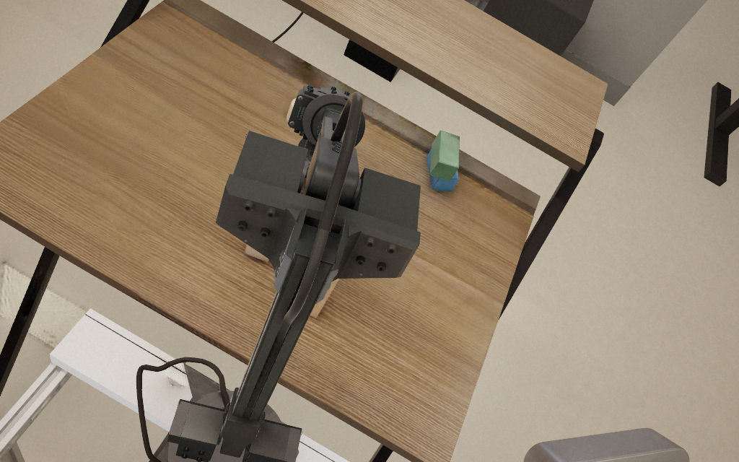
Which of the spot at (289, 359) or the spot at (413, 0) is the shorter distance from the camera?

the spot at (289, 359)

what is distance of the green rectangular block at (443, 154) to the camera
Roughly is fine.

85 cm

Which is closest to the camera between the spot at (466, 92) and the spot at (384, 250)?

the spot at (384, 250)

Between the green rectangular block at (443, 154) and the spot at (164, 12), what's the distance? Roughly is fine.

45 cm

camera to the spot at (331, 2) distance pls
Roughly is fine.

83 cm

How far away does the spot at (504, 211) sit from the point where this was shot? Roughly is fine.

91 cm

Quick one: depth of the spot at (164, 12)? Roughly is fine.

91 cm

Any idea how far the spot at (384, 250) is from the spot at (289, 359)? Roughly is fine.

38 cm

